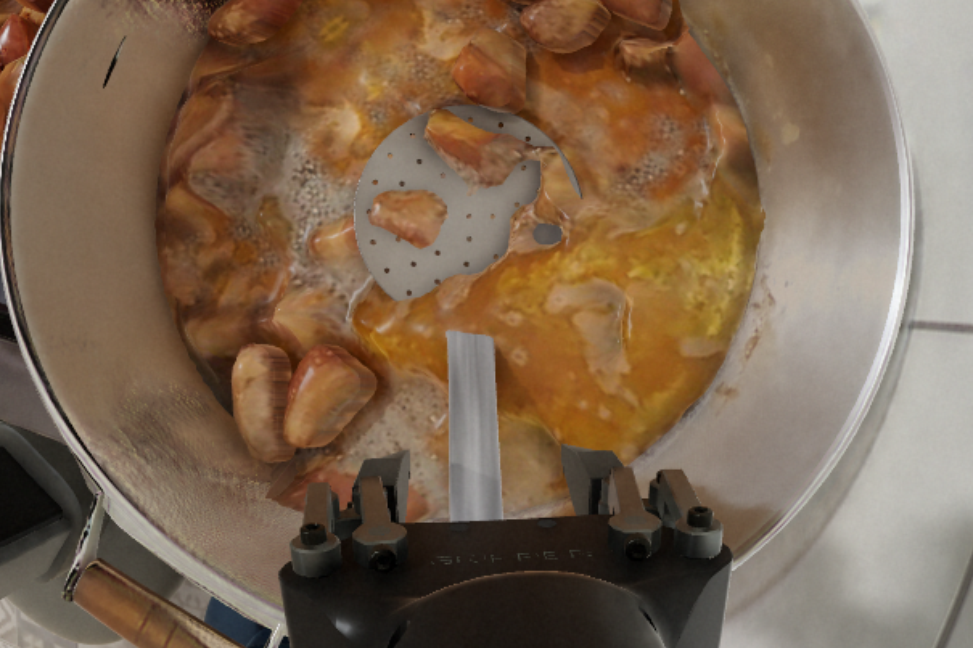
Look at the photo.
Question: Need the left-right offset of the slotted skimmer near (404, 153) wrt the fingertips.
Answer: 3.5 cm to the left

Question: How far ahead, along the approach direction, is the slotted skimmer near (404, 153) from the gripper fingers?
Answer: around 8.2 cm

Question: what depth is the spot at (505, 57) at
Answer: around 28.1 cm

